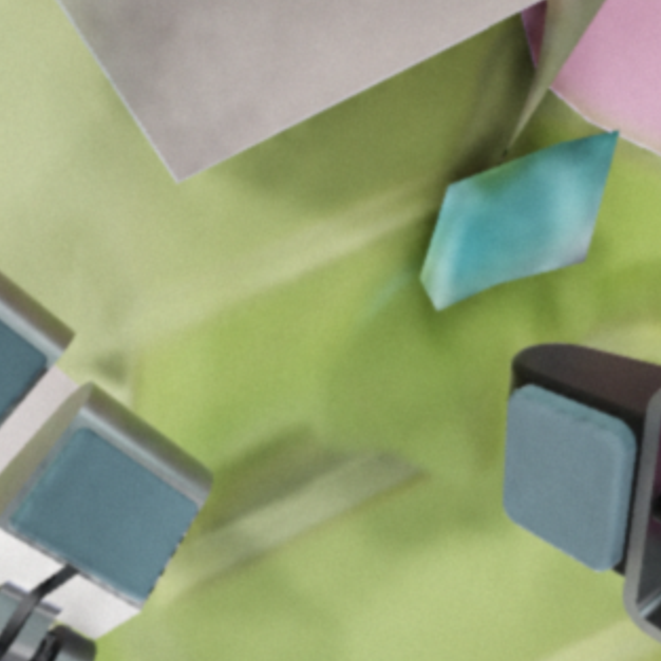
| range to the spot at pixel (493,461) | 17.5 cm |
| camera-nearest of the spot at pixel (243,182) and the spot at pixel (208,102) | the spot at pixel (208,102) |
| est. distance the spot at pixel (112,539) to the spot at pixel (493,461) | 10.6 cm |
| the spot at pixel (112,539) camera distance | 9.8 cm |
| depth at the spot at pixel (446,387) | 17.6 cm |
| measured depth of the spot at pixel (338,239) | 17.8 cm |
